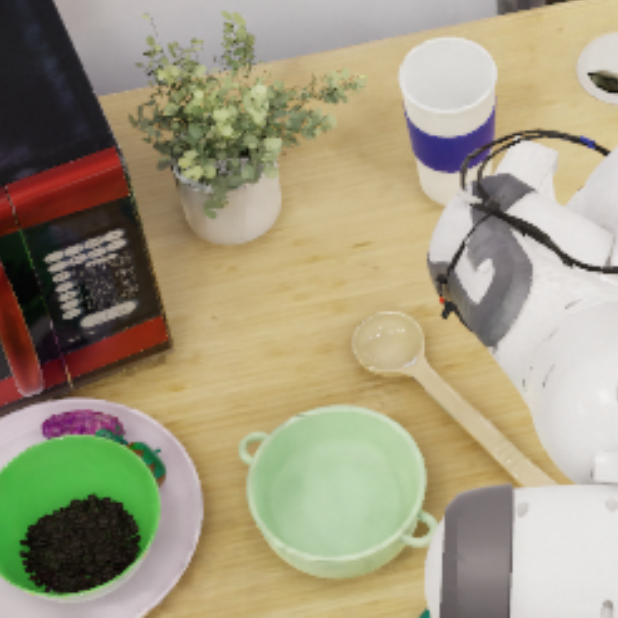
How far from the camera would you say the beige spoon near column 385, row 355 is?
Measured from the camera, the beige spoon near column 385, row 355 is 222 cm away.
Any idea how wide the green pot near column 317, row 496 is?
The green pot near column 317, row 496 is roughly 15 cm across.
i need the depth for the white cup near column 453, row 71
The camera is separated from the white cup near column 453, row 71 by 226 cm.
